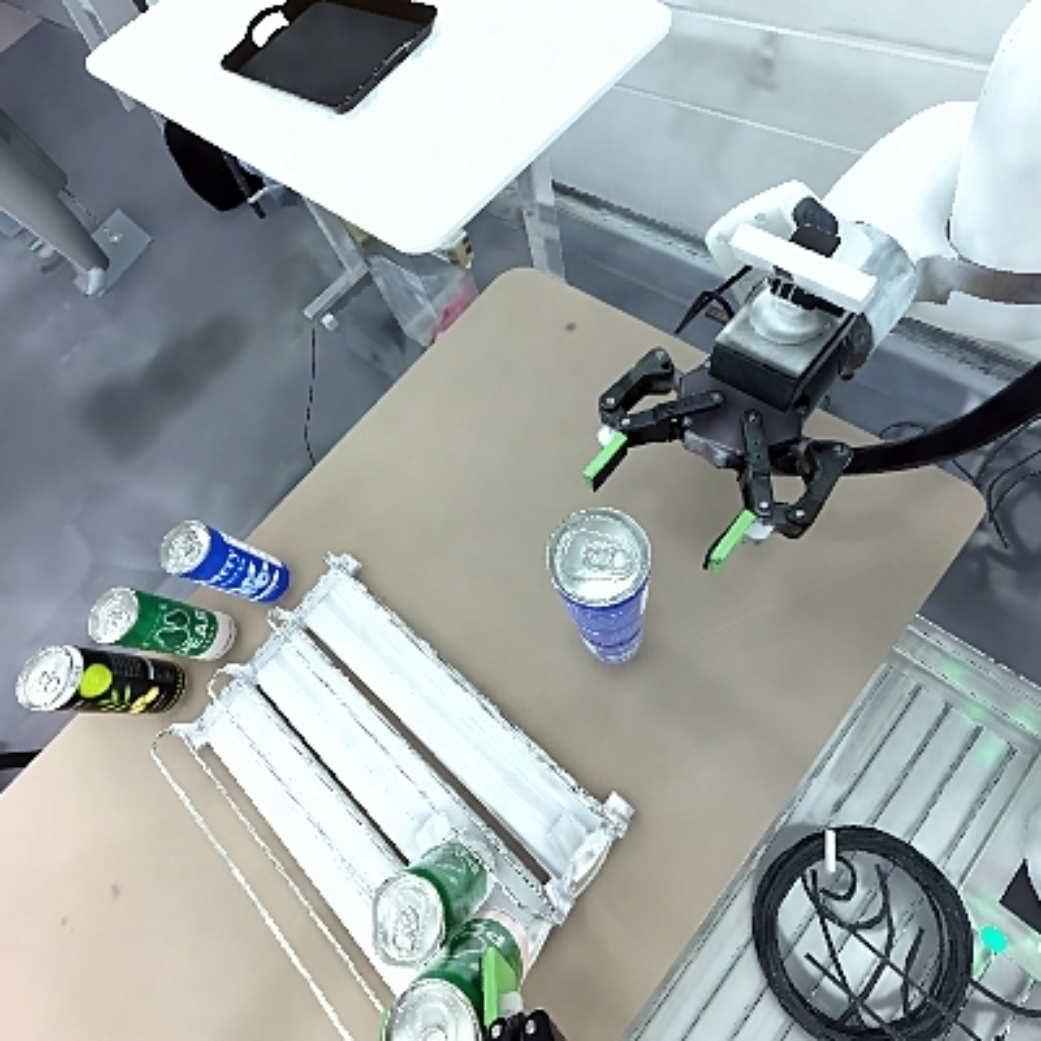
Estimate the camera's range to the green can at (204, 633). 540 mm
For my lab report, what is the width of the blue water can at (584, 555)? 49 mm
Looking at this photo, is the blue water can at (584, 555) or the black can at (126, 677) farther from where the picture was taken? the black can
How far would I have to move to get from the black can at (126, 677) to the white can rack at (316, 688) in a straight line? 176 mm
